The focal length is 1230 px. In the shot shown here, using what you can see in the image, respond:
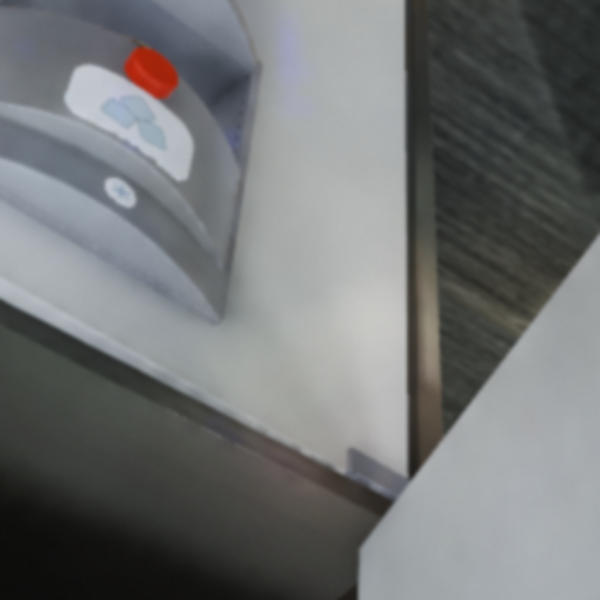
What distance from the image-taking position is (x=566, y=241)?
1.40 metres

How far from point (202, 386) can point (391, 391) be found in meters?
0.09

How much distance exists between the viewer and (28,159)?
385 millimetres

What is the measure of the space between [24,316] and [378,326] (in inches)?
6.16

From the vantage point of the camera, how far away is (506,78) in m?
1.27

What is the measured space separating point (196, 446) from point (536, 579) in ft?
0.45

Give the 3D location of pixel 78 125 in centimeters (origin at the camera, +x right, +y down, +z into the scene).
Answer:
(-6.8, -5.3, 39.7)

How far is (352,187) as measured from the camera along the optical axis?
0.54 m

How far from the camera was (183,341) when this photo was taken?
40.1 cm

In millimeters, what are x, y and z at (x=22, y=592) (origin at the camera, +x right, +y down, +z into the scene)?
(-100, 105, 445)

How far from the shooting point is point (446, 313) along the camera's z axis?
147.4 cm

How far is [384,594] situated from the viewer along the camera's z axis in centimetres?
37.7

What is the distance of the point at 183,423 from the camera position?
385mm

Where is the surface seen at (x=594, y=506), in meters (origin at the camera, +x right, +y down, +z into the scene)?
(0.067, 0.047, 0.275)

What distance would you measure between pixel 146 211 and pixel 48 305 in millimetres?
49

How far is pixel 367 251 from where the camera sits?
0.51 meters
